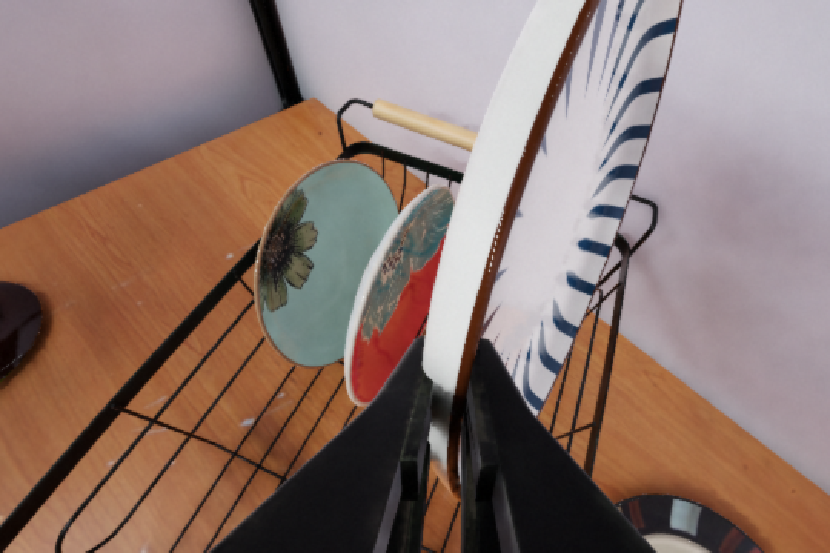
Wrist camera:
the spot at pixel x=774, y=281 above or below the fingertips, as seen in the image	above
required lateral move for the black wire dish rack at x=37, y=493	left
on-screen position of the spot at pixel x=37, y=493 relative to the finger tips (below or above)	below
